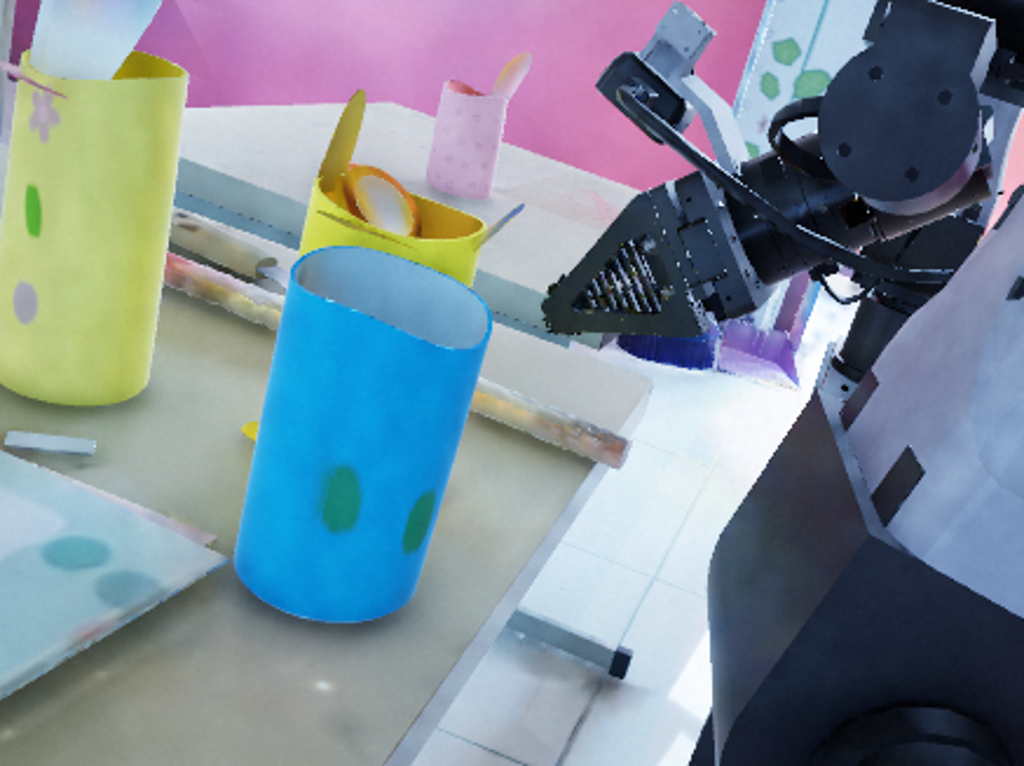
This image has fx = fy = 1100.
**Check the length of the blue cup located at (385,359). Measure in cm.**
13.1

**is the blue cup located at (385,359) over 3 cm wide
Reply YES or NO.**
YES.

